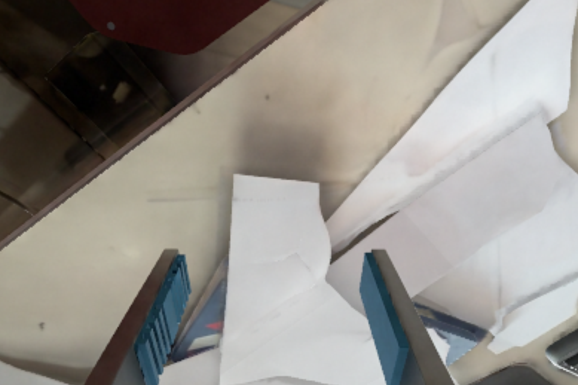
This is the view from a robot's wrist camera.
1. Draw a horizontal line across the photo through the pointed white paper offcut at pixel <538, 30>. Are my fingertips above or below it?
below
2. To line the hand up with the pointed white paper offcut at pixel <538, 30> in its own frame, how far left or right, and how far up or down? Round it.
right: 11 cm, up: 9 cm
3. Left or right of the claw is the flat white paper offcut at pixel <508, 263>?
right
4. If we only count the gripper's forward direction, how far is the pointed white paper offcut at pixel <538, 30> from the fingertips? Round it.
4 cm
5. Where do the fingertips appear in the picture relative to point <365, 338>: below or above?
above
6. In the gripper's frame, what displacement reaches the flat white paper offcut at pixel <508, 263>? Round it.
right: 15 cm, down: 4 cm, forward: 6 cm
